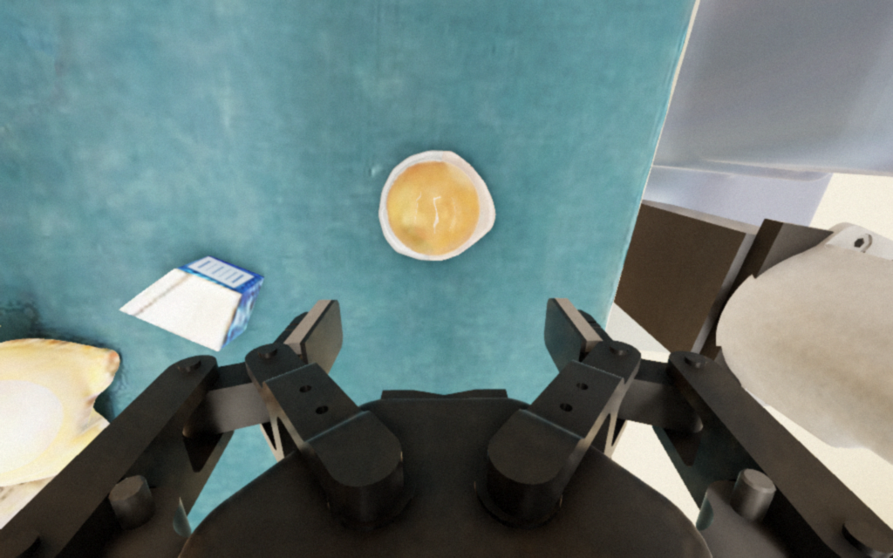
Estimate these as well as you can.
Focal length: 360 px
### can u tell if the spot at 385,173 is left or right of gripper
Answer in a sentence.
To bring the tool in line with the spot at 385,173, nudge it left.

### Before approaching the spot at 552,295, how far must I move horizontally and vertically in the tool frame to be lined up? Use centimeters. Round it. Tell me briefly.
Shift 10 centimetres right and 6 centimetres down.

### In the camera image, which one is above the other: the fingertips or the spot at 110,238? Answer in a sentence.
The spot at 110,238 appears above the fingertips in the camera image.

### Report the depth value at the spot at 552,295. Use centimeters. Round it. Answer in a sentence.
Looking through the camera, the spot at 552,295 is about 33 centimetres away.

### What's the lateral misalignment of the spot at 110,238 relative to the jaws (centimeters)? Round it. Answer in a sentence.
Measured sideways from the fingers, the position of the spot at 110,238 is 29 centimetres left.

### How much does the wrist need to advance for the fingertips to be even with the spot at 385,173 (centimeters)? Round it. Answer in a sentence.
Projected onto the approach axis, the distance from the fingertips to the spot at 385,173 comes to 17 centimetres.

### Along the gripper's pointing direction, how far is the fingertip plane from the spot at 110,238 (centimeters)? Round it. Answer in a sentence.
Projected onto the approach axis, the distance from the fingertips to the spot at 110,238 comes to 16 centimetres.

